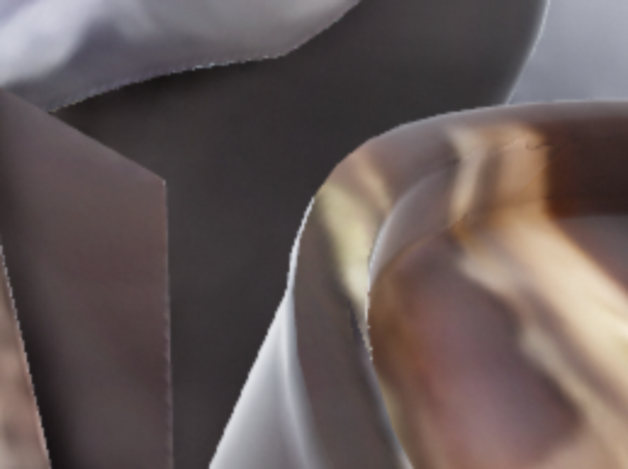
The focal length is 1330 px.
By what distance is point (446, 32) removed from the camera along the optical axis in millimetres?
628

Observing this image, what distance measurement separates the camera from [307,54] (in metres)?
0.560

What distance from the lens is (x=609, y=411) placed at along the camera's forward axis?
23.4 centimetres

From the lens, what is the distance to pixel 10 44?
1.329ft

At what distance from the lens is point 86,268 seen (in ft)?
0.981

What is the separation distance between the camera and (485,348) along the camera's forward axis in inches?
9.52

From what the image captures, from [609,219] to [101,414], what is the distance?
0.403ft

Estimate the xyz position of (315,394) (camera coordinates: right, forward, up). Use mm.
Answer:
(0, 193, -23)

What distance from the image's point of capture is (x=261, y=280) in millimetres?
654

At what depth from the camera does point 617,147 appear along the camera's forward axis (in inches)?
11.85

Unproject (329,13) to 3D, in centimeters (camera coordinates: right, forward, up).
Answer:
(0.6, 51.9, 8.5)

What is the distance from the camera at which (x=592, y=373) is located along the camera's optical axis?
0.242 meters

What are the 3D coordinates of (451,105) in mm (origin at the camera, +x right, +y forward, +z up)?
(69, 670, 64)
